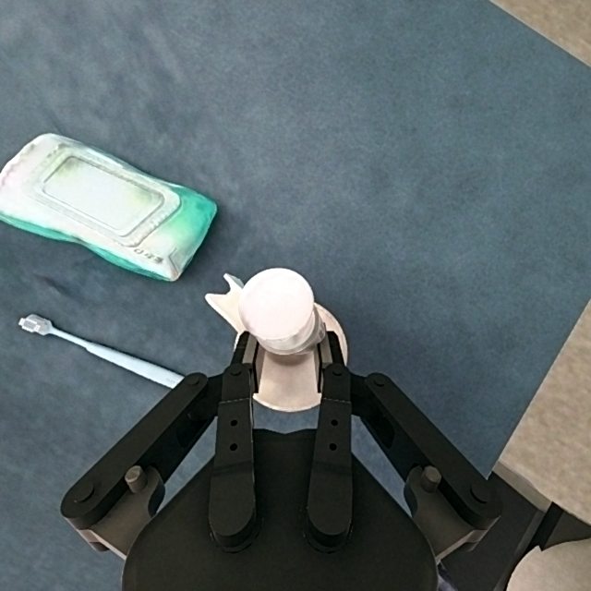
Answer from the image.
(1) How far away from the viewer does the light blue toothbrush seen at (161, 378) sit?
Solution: about 27.3 cm
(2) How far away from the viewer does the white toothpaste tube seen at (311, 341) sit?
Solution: about 13.0 cm
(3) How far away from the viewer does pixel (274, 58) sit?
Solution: about 29.1 cm
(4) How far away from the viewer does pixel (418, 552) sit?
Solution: about 7.0 cm
